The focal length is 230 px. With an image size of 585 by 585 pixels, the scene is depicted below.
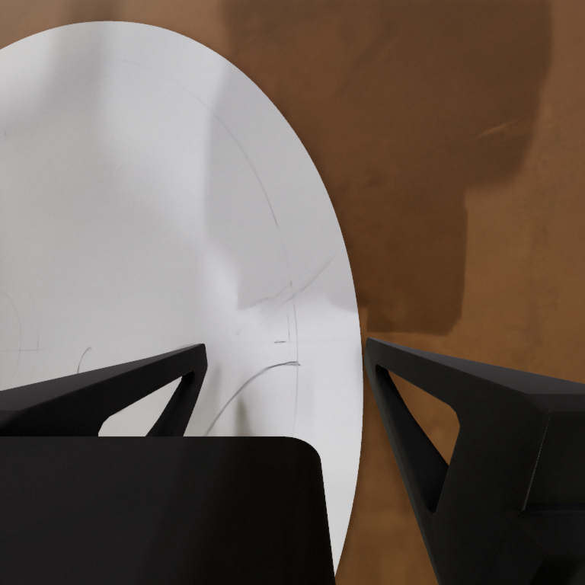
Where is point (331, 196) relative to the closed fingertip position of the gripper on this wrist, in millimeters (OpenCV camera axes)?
(29, -92, 31)

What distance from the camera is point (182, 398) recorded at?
0.311ft

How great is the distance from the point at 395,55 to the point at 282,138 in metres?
0.090

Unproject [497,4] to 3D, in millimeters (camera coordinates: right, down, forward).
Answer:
(126, -177, 139)

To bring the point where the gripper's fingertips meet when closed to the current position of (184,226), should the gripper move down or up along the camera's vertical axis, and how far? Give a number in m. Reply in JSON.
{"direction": "up", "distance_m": 0.078}

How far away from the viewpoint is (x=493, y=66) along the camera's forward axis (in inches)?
5.32

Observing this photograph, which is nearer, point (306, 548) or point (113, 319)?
point (306, 548)

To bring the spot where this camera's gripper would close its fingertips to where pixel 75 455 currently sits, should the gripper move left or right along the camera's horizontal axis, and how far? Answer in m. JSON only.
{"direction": "left", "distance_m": 0.028}

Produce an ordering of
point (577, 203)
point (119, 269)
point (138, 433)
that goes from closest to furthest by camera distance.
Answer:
point (577, 203) → point (138, 433) → point (119, 269)

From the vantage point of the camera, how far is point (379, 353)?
3.77 inches

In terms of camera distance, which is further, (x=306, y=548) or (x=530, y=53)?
(x=530, y=53)

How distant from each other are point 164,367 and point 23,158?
0.963 ft

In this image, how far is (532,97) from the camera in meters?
0.128

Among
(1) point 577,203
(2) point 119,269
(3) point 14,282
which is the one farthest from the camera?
(3) point 14,282

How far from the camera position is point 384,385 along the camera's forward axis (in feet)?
0.316

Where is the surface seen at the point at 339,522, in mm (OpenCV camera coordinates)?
(25, 120, 119)

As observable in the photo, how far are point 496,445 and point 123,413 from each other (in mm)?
198

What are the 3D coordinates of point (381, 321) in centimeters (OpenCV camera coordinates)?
(5.1, 1.6, 13.0)

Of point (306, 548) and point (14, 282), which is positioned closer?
point (306, 548)

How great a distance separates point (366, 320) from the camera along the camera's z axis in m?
0.132

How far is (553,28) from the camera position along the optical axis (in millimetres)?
131

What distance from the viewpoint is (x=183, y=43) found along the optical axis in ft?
0.618

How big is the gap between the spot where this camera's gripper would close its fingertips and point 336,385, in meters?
0.038

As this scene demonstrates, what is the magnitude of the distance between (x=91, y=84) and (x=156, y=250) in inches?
7.27

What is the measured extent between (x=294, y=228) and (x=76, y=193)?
7.71 inches

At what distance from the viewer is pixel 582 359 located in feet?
0.356

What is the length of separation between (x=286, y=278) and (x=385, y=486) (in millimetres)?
125
